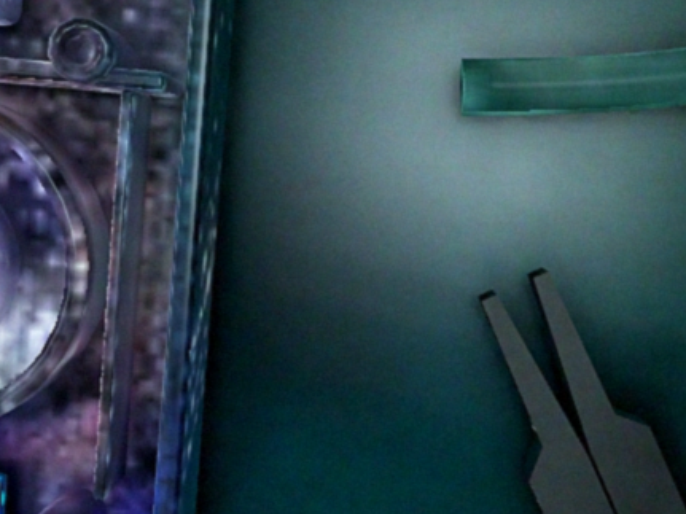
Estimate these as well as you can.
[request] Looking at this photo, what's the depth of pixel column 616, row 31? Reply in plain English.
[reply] Estimated at 0.166 metres.
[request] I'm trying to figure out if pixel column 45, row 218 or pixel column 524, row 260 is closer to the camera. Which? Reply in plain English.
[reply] Pixel column 45, row 218 is nearer.
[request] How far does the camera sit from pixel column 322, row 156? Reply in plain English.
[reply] Somewhere near 0.169 metres.
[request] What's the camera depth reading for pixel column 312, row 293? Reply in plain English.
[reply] Around 0.171 metres.
